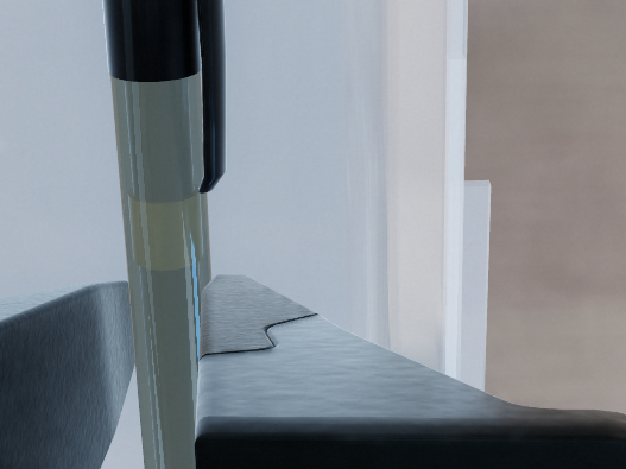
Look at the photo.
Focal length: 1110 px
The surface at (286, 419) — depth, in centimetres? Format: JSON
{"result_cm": 6.3}
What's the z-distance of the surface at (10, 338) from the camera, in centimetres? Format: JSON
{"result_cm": 9.8}
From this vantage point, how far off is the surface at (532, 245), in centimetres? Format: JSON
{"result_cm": 15.2}
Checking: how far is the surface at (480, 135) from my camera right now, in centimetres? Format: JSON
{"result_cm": 14.6}
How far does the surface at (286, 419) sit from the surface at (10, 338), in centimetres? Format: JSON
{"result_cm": 4.2}
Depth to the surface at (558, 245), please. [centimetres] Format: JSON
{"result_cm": 15.2}
